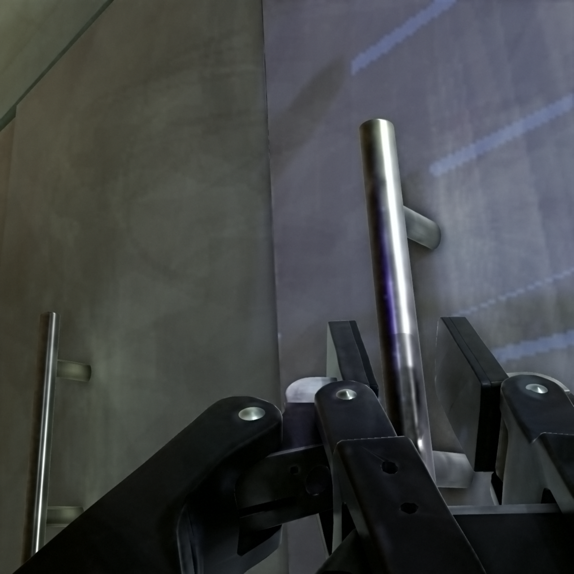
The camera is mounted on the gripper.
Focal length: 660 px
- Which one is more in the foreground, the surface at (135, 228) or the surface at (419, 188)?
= surface at (419, 188)
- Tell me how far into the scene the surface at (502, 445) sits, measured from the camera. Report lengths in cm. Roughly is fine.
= 13
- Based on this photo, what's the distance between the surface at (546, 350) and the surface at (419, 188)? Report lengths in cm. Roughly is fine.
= 7
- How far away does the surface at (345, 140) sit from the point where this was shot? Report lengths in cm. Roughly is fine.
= 26
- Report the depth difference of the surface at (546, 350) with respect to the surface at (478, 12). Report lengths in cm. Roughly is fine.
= -4
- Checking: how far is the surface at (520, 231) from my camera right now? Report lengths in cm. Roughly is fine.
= 20
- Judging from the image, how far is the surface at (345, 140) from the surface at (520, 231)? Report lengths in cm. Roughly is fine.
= 9
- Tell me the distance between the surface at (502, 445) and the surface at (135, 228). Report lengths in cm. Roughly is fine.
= 28
